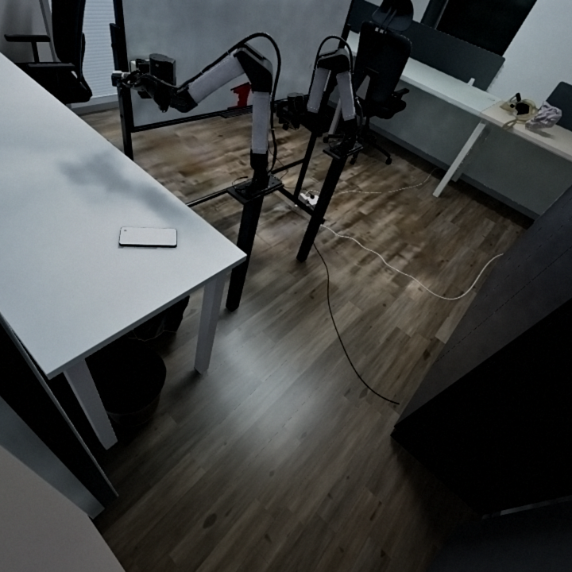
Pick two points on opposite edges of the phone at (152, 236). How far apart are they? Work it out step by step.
True size ≈ 16.1 cm
Opposite edges: (119, 236), (177, 237)
Size in the image = √((177 − 119)² + (237 − 236)²) = 58 px
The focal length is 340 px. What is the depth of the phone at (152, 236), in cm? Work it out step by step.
Distance from the camera = focal length × true size / size in the image = 340 × 16.1 / 58 = 94.4 cm
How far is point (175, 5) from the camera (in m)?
1.111
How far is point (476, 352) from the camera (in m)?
1.243
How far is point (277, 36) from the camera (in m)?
1.475
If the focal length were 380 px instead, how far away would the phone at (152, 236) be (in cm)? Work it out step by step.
Distance from the camera = focal length × true size / size in the image = 380 × 16.1 / 58 = 105.5 cm
